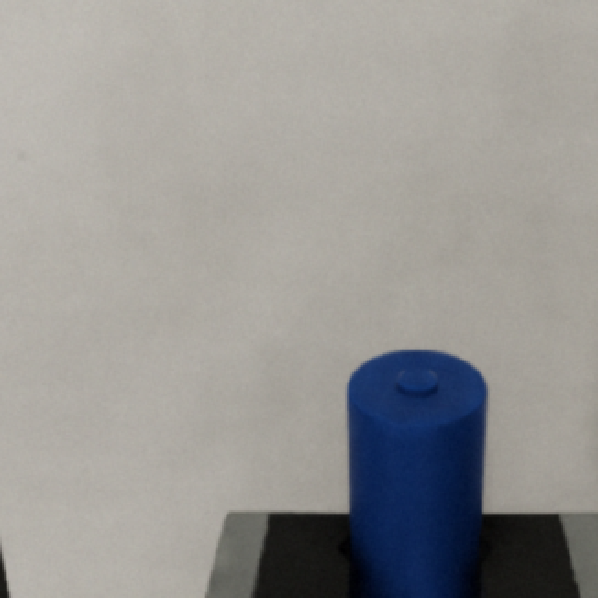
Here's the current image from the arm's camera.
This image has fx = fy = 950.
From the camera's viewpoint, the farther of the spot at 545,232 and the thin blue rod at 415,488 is the spot at 545,232.
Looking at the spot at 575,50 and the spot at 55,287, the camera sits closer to the spot at 575,50.
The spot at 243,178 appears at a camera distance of 14 centimetres.
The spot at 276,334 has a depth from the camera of 15 centimetres.
